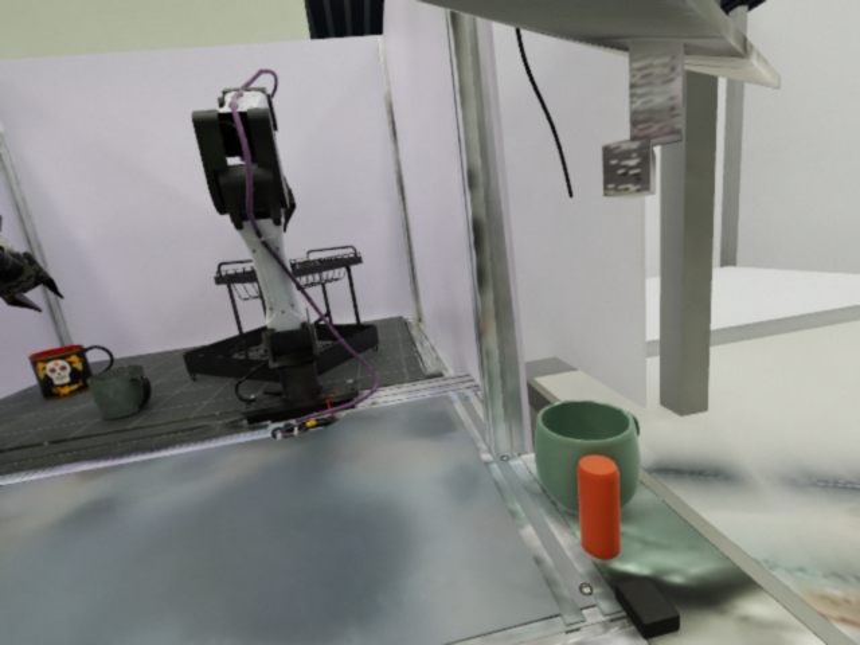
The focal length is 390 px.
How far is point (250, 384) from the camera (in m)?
0.88
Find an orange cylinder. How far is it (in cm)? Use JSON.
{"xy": [595, 527], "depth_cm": 31.1}
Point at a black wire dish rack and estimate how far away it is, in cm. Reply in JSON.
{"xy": [204, 358], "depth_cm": 90.9}
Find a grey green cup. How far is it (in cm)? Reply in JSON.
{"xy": [124, 390], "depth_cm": 76.2}
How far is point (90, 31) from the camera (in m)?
1.21
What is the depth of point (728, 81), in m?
1.50
